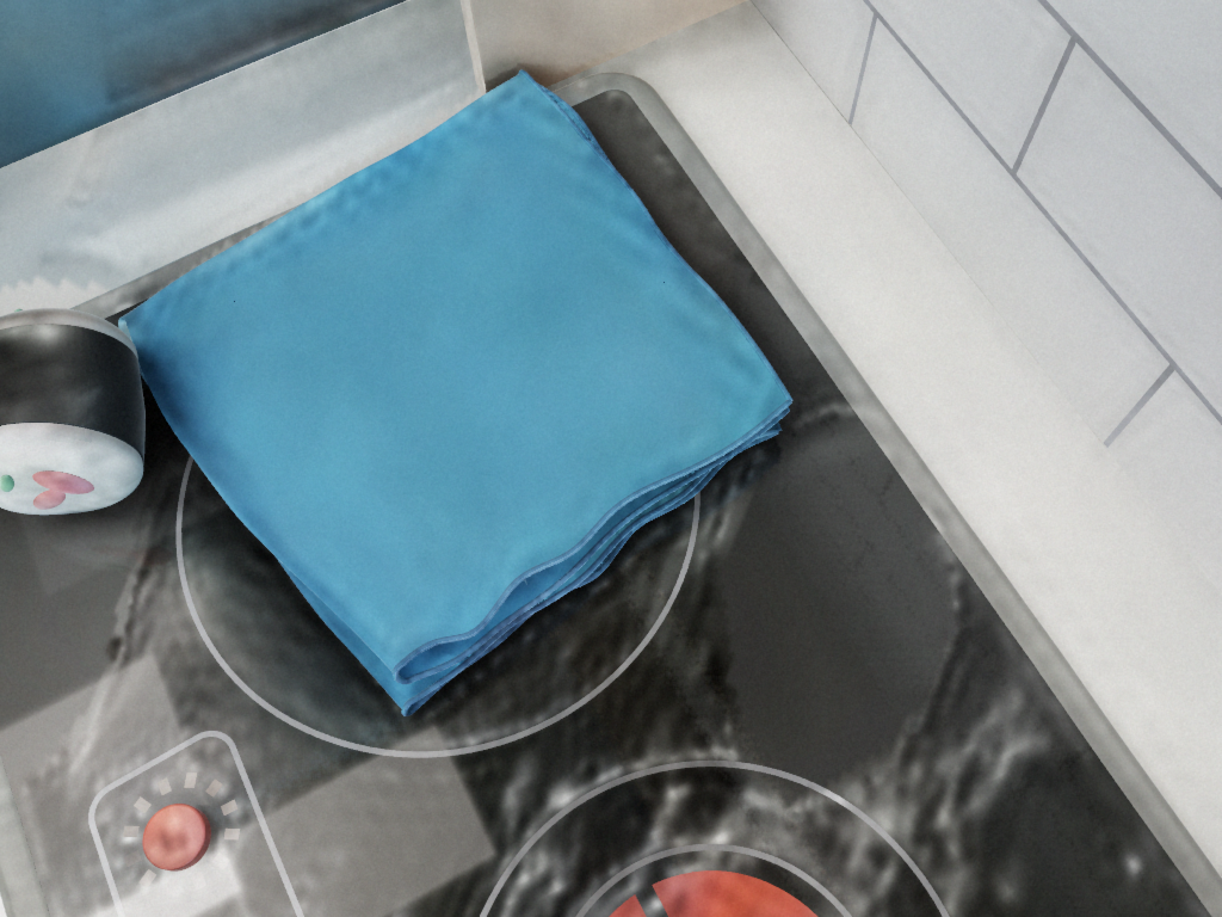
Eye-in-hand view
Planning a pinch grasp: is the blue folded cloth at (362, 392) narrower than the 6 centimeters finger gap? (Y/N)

N

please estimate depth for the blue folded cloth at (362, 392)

about 24.0 centimeters

